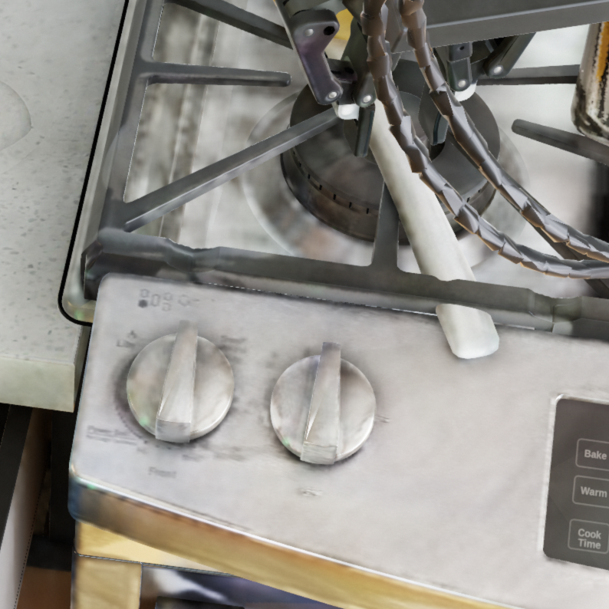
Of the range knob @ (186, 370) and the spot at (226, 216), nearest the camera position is the range knob @ (186, 370).
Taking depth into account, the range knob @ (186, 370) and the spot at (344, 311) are 3.7 in apart.
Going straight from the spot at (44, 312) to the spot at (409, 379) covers 7.4 in.
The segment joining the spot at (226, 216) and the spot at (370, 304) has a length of 5.7 in.
